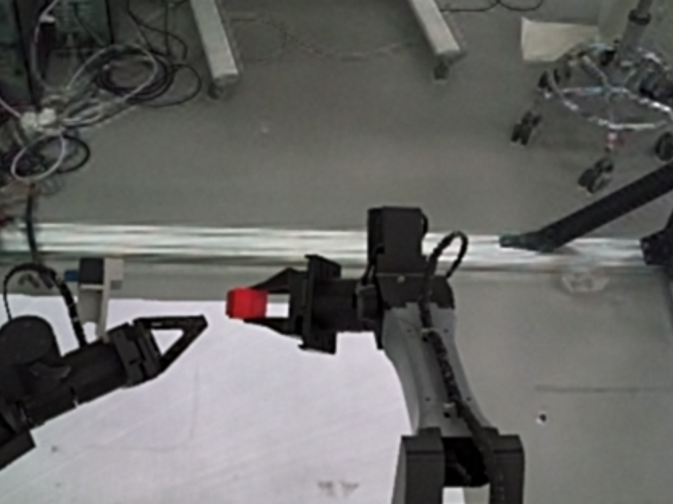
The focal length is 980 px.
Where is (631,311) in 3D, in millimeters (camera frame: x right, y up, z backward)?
(660, -134, -2216)

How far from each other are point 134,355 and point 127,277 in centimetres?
117.2

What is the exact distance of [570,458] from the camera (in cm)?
193.7

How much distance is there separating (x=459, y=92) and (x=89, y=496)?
1.823 meters

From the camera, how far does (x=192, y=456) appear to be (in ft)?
3.910

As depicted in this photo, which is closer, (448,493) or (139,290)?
(448,493)

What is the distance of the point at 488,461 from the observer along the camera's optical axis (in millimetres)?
716

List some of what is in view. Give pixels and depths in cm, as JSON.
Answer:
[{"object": "red toy building block", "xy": [240, 308], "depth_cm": 106.8}]

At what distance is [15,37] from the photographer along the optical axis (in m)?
2.323

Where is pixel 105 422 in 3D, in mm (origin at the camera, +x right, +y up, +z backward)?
(-289, -213, -1211)

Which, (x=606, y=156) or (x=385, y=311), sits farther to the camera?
(x=606, y=156)

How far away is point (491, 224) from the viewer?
235.9 centimetres

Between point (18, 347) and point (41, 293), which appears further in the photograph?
point (41, 293)

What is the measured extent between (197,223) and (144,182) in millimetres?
184

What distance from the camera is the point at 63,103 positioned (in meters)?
2.502

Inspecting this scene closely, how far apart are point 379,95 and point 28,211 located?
99.1cm

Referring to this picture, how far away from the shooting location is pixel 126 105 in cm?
250.0

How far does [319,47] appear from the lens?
2.771 m
